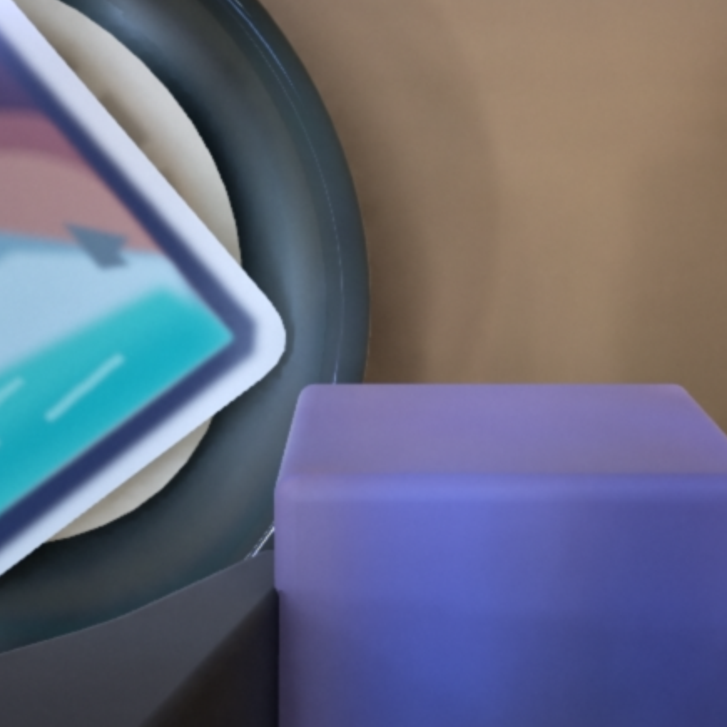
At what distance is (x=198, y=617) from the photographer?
80 millimetres

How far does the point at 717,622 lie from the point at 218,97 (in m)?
0.090

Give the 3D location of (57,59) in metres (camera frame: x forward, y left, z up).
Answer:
(0.157, 0.030, 0.030)

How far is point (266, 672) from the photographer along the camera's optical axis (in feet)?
0.285

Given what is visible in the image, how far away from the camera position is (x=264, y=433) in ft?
0.550

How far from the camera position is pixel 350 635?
9.1 cm

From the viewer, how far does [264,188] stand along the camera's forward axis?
164 mm

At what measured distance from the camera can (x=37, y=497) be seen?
17.1 cm

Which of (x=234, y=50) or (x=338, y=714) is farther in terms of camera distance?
(x=234, y=50)

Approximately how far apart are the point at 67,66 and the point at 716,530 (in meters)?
0.091

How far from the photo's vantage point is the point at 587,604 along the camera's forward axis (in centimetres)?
9.1

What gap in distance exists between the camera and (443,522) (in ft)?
0.295

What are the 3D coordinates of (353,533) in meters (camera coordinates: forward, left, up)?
(0.090, 0.001, -0.009)

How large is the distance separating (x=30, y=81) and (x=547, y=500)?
88mm

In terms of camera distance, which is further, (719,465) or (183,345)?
(183,345)

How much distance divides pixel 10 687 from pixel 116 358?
10.4 centimetres
